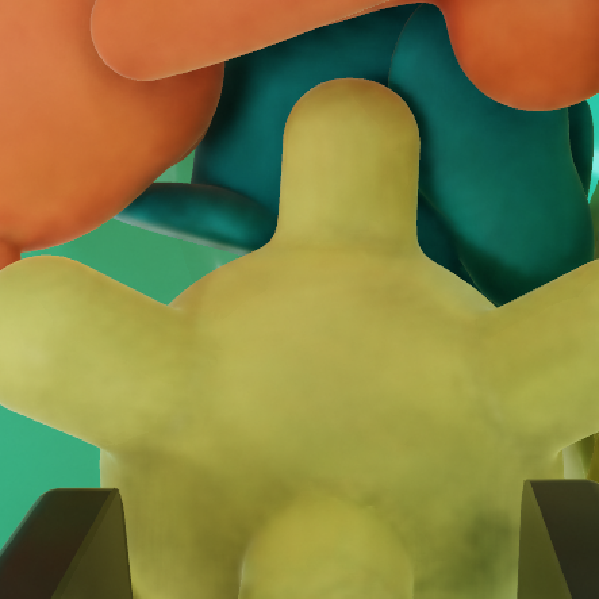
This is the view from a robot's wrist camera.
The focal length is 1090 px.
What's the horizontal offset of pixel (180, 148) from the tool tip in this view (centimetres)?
left 1.6
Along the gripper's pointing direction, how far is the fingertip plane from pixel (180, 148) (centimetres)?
3.4
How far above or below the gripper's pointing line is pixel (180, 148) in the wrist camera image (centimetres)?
up 3.3
